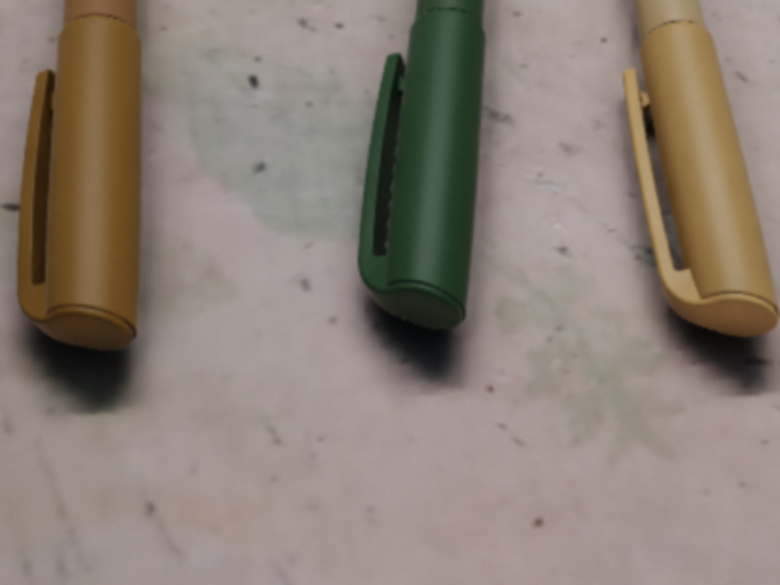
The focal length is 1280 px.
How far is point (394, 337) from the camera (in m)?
0.192
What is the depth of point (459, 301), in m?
0.184
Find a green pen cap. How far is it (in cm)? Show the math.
Pixel: (442, 129)
Edges: (367, 161), (478, 171)
Size in pixels = √((478 − 367)² + (171 − 161)²) = 111 px
Physical size ≈ 1.8 cm
Depth = focal length × physical size / size in pixels = 1280 × 1.8 / 111 = 20.8 cm
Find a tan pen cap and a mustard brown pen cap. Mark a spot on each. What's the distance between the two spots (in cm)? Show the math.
Tan pen cap: at (729, 256), depth ≈ 19.1 cm
Mustard brown pen cap: at (101, 88), depth ≈ 19.7 cm
Gap in the image plane ≈ 9.9 cm
Depth gap = 19.7 − 19.1 = 0.6 cm
Distance = √(gap in the image plane² + depth gap²) = √(9.9² + 0.6²) = 9.9 cm
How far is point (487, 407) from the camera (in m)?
0.187
